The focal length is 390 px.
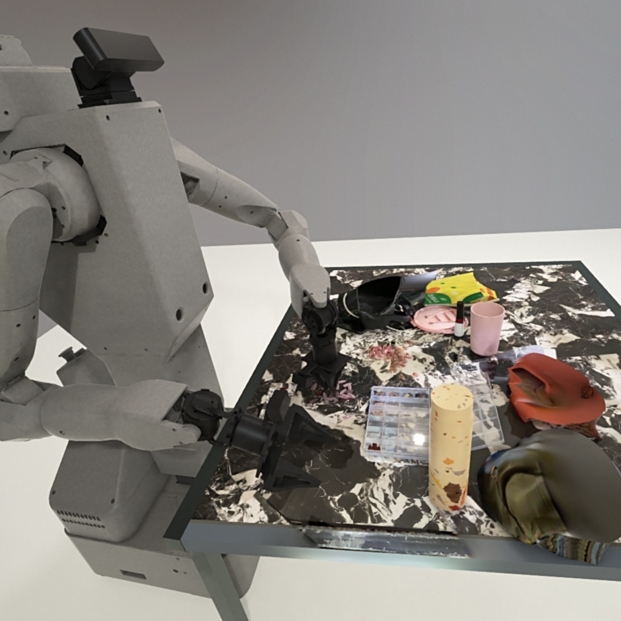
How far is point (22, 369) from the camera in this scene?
2.545 ft

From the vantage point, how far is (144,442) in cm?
66.9

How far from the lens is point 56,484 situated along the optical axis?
3.328ft

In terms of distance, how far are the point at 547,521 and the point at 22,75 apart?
110.6 centimetres

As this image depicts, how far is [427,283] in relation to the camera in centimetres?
133.0

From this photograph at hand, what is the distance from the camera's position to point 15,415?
28.84 inches

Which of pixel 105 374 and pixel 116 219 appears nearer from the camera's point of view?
pixel 116 219

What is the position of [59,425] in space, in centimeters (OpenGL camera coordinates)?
(-44.9, -20.6, -70.3)

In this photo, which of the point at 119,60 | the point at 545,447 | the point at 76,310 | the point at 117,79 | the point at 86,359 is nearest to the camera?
the point at 119,60

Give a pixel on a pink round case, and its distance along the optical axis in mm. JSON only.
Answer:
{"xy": [431, 318], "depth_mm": 1223}

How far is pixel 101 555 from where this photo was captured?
3.419 feet

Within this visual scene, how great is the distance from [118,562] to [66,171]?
3.244ft

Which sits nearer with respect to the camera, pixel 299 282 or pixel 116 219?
pixel 116 219

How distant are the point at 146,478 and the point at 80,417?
45.0 cm

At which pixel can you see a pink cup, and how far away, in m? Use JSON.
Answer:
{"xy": [493, 320], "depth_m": 0.979}

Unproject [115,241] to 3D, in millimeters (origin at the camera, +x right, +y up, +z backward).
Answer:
(-354, 126, -713)

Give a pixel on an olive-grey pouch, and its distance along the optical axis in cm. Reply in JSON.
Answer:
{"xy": [563, 473], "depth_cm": 66.4}

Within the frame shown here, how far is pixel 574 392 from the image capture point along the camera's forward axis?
86.2cm

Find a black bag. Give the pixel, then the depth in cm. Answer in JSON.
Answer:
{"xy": [360, 302], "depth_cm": 126.3}

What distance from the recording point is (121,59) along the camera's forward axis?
1.968 feet

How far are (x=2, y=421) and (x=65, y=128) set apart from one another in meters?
0.54

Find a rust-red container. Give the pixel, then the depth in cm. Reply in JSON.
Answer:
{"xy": [560, 395], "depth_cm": 85.7}

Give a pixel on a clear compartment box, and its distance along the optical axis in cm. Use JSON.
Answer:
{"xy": [407, 426], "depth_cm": 86.7}
